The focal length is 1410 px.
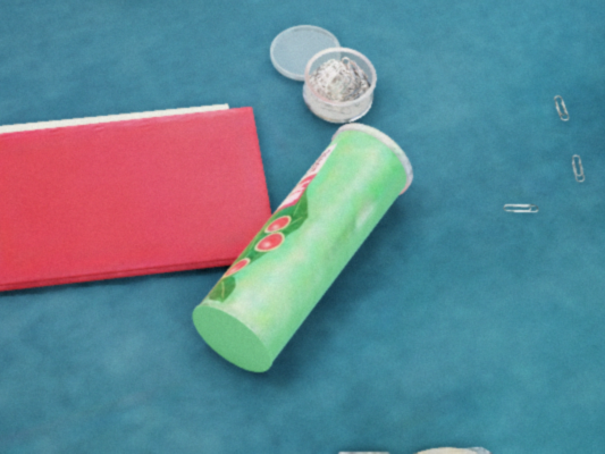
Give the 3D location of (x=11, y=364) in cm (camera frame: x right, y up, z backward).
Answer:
(-21.5, -10.2, -104.1)

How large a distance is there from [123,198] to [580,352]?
1.232 feet

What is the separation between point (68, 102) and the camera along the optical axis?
1.196 meters

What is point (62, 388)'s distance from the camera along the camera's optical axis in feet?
3.374

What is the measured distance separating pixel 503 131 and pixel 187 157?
0.263 meters

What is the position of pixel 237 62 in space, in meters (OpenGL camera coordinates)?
(-0.056, 0.142, -1.223)

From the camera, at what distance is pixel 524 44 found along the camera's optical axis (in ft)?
4.048

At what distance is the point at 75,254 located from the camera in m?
1.088

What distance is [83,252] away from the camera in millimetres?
1089

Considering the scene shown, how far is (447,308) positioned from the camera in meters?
1.069

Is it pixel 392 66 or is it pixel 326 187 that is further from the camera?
pixel 392 66

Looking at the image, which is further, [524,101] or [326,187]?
[524,101]

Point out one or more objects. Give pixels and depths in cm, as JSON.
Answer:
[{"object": "red book", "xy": [80, 184], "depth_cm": 112.9}, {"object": "green chips can", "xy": [336, 186], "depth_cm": 105.3}]

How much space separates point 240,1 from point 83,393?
0.418m

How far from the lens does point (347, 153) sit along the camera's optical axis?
107.2 centimetres

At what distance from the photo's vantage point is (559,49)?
123.0cm

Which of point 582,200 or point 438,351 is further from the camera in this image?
point 582,200

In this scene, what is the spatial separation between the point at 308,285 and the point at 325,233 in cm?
4.2
